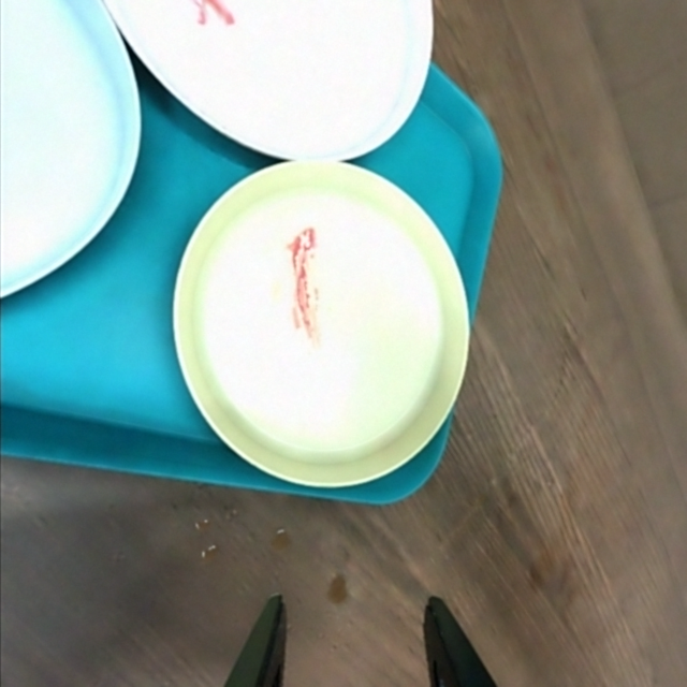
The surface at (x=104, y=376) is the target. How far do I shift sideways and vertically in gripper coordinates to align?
left 11.5 cm; up 4.5 cm

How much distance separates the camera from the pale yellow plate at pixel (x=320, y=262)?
19.4 cm

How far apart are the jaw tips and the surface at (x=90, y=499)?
13.1 cm

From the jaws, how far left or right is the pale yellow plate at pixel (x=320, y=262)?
left 1.8 cm

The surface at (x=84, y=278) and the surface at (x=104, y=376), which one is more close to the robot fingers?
the surface at (x=104, y=376)

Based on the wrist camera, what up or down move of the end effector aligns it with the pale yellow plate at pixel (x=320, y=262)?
up 9.3 cm

